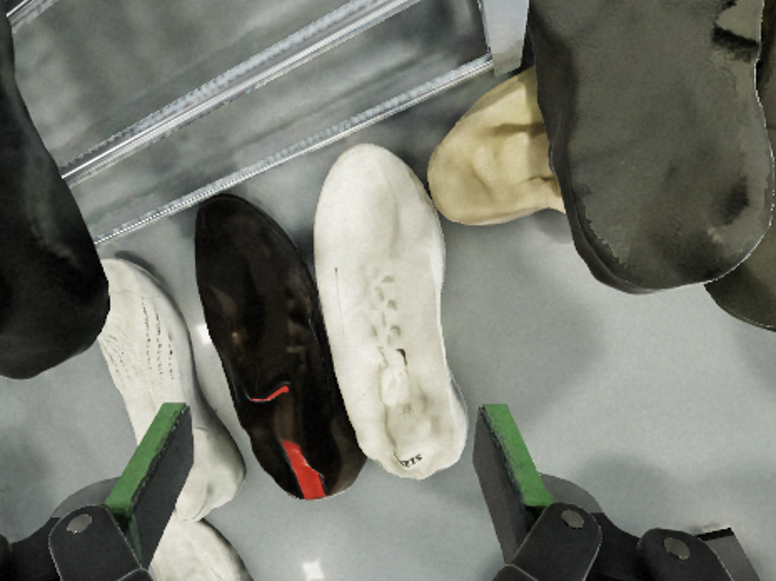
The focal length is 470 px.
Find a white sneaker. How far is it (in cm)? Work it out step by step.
Position in the image: (411, 423)
Endpoints: (364, 143), (410, 477)
Apparent size = √((410 − 364)² + (477 − 143)²) = 337 px
Physical size ≈ 24.6 cm
Distance = focal length × physical size / apparent size = 470 × 24.6 / 337 = 34.3 cm
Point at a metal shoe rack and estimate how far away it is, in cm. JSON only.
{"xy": [356, 20], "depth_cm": 14.8}
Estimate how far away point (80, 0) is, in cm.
40.1
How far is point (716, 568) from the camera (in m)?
0.089
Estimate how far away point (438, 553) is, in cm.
42.5
